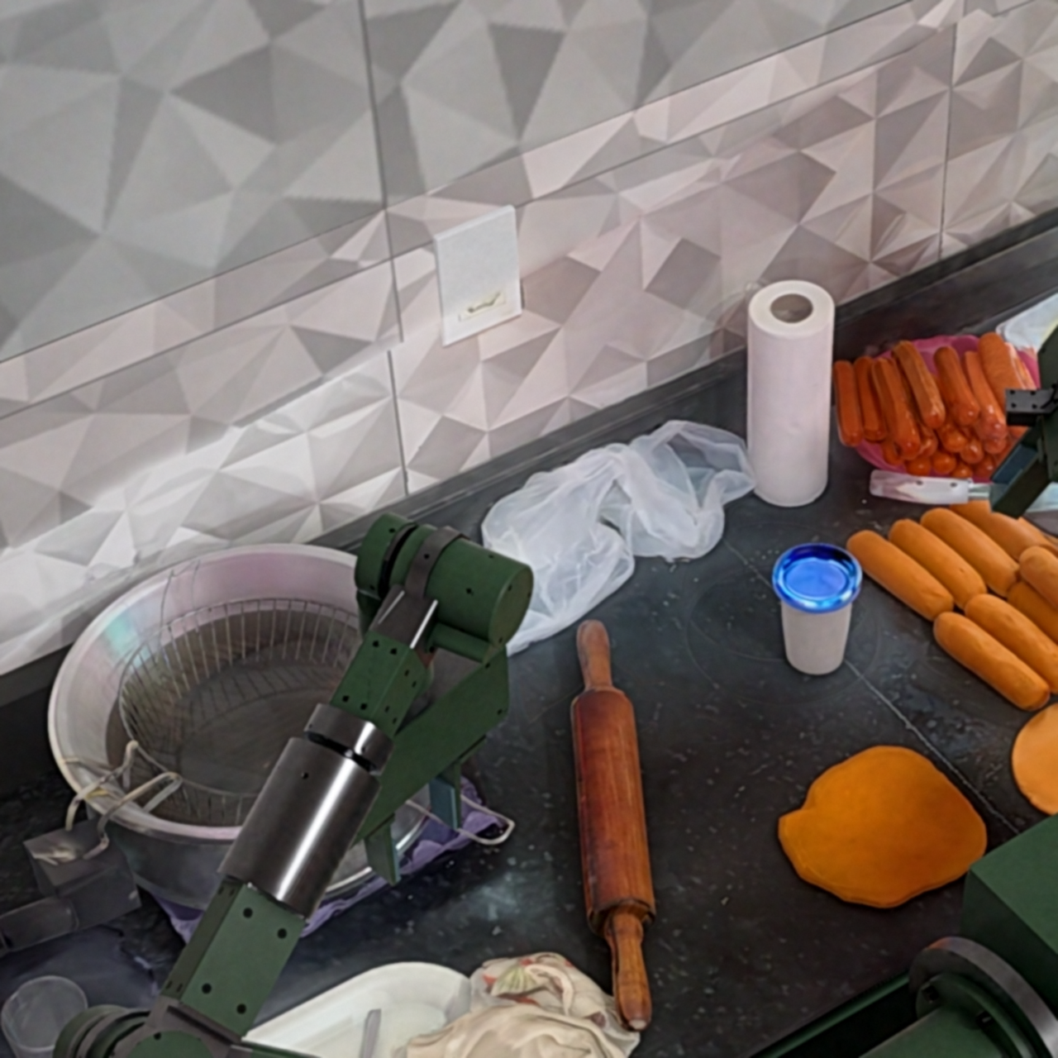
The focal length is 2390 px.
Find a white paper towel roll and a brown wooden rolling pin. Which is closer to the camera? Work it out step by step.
White paper towel roll: at (798, 313), depth ≈ 214.7 cm
Brown wooden rolling pin: at (602, 774), depth ≈ 193.4 cm
Depths: 193.4 < 214.7
Answer: brown wooden rolling pin
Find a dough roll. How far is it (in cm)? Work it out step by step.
Pixel: (1018, 683)
Edges: (936, 618), (1044, 704)
Span in pixels = √((1044 - 936)² + (704 - 618)²) = 138 px
Actual span ≈ 12.4 cm
Distance = focal length · actual span / span in pixels = 2390 · 12.4 / 138 = 214.8 cm
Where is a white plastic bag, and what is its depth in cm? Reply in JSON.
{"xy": [572, 550], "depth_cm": 212.3}
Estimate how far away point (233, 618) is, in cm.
200.1
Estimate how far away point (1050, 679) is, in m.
2.025
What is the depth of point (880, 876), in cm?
189.9
